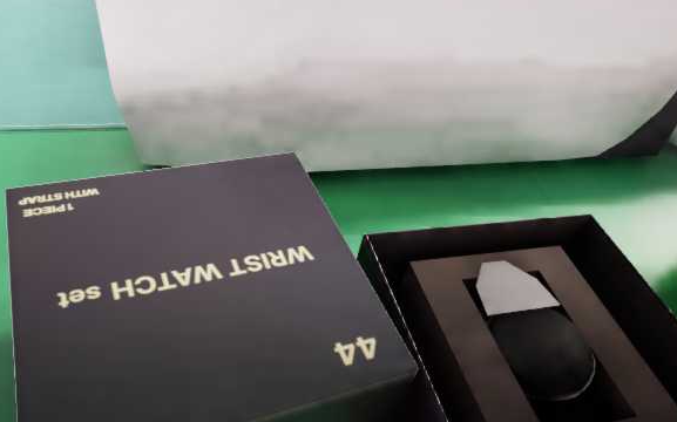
### Point (120, 142) is how far from the camera?
Roughly 12.4 inches.

### Find the distance between point (219, 375) and point (451, 182).
Roughly 8.5 inches.

### Quick one: depth of point (451, 182)?
Roughly 13.3 inches.

### From this vantage point, how far off is point (365, 356)?
Roughly 6.4 inches.

### Estimate how far from the lens point (219, 375) is.
Roughly 5.9 inches.

### If I'm looking through this camera, how far away is point (421, 300)?
Roughly 7.8 inches.

